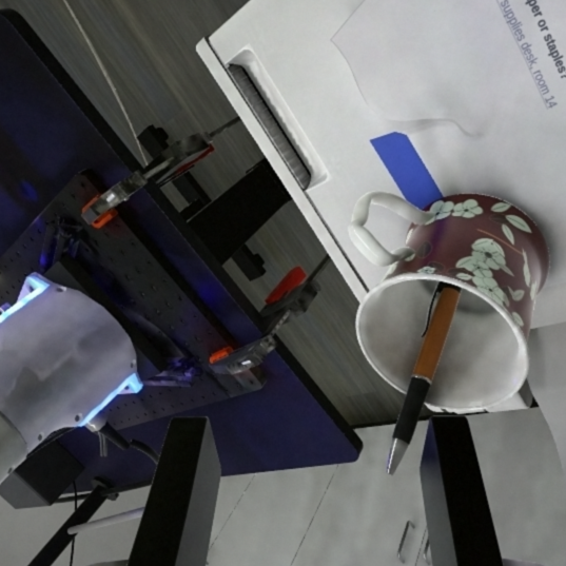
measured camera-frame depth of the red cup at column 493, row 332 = 0.316 meters
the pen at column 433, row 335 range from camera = 0.300 meters
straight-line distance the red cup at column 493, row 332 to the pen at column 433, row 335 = 0.047 meters
